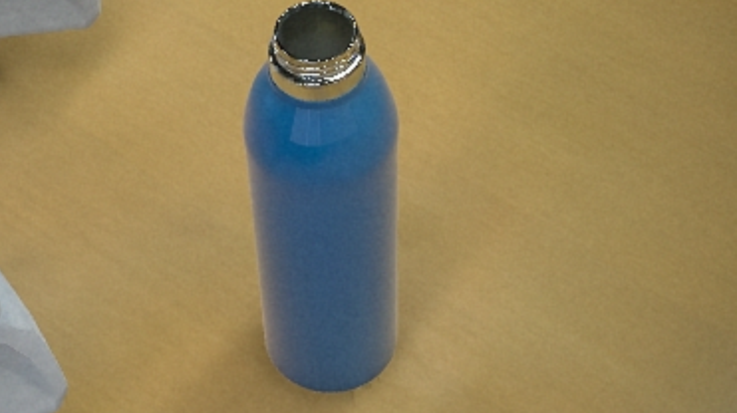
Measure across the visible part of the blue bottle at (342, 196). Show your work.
True span: about 6.5 cm
Opposite edges: (250, 196), (397, 196)
Apparent span = 397 - 250 = 147 px
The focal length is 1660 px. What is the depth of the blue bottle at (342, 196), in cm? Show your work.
Distance from the camera = focal length * true span / apparent span = 1660 * 6.5 / 147 = 73.4 cm
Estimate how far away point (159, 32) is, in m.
0.994
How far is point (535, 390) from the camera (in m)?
0.832
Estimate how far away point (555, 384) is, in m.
0.833
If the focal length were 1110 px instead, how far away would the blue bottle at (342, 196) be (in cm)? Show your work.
Distance from the camera = focal length * true span / apparent span = 1110 * 6.5 / 147 = 49.1 cm
